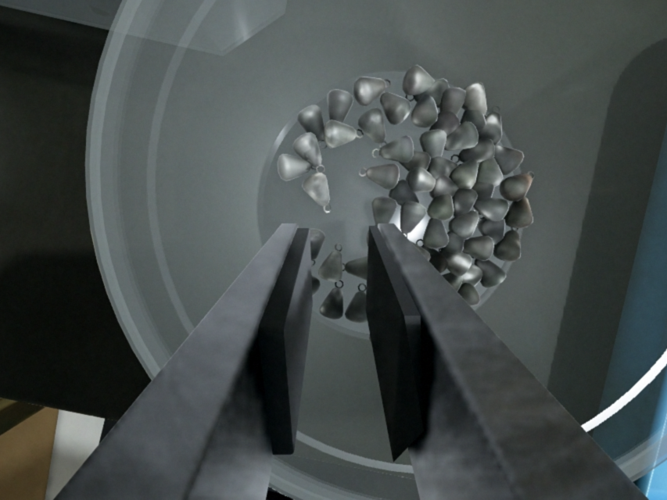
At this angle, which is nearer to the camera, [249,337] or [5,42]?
[249,337]

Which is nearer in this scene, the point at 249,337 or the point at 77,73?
the point at 249,337

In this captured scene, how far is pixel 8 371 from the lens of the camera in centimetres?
11.7

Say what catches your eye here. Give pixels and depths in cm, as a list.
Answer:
- sinker (362,86): 9.4 cm

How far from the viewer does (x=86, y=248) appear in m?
0.112

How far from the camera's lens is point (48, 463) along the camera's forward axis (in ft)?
2.162

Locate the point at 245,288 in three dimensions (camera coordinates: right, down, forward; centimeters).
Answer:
(-1.2, 0.5, 4.2)

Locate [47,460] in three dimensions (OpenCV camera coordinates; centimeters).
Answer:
(-62.4, 46.3, 65.5)

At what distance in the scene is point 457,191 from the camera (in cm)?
10.0

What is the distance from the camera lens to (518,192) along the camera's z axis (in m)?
0.096

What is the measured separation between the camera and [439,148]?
0.318 feet

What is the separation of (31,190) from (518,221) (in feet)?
0.578

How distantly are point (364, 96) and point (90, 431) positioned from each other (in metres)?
0.910

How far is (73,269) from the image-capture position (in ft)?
0.369

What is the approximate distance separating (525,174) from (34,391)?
0.666 ft

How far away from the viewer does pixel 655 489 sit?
11.3 cm

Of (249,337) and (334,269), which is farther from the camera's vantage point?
(334,269)

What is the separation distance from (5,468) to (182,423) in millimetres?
899
